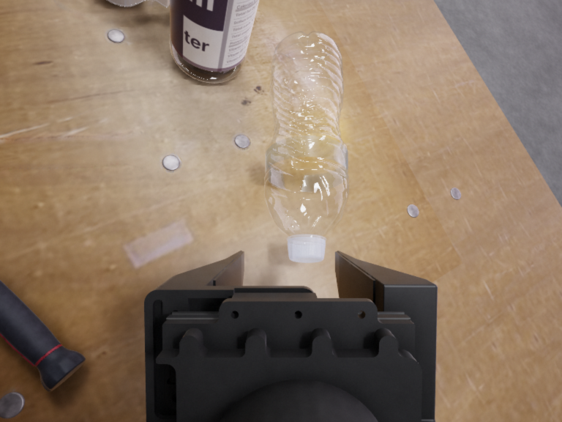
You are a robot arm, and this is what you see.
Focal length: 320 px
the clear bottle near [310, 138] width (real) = 5.3 cm
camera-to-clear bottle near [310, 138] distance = 22.5 cm
